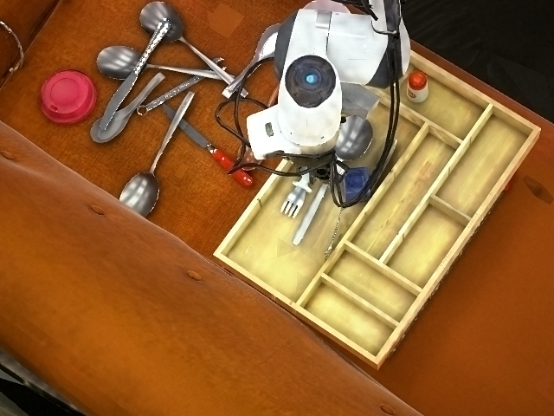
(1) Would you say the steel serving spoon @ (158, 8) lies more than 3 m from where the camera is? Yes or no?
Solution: no
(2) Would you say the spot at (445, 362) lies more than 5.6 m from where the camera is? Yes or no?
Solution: no
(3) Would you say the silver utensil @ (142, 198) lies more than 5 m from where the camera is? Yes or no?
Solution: no
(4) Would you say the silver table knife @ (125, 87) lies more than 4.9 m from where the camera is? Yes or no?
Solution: no
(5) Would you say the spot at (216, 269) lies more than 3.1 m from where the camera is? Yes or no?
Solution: no
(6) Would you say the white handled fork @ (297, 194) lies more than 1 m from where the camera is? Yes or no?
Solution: yes
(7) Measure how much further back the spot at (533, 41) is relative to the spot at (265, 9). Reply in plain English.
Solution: The camera's distance to the spot at (533, 41) is greater than its distance to the spot at (265, 9) by 0.45 m.
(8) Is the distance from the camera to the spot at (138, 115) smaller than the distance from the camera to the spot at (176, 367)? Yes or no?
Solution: no
